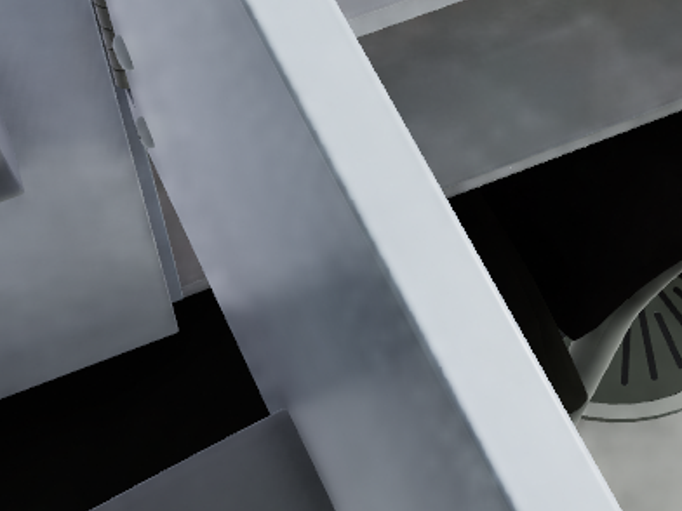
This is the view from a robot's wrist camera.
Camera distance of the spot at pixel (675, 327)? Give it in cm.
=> 99.3 cm
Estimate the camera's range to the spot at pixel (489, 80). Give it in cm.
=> 48.1 cm
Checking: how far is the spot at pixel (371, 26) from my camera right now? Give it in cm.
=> 36.8 cm
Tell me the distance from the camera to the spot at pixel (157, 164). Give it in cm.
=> 33.9 cm
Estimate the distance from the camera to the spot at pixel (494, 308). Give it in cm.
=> 13.0 cm
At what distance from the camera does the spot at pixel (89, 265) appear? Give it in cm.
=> 38.7 cm
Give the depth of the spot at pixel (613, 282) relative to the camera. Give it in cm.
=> 54.3 cm
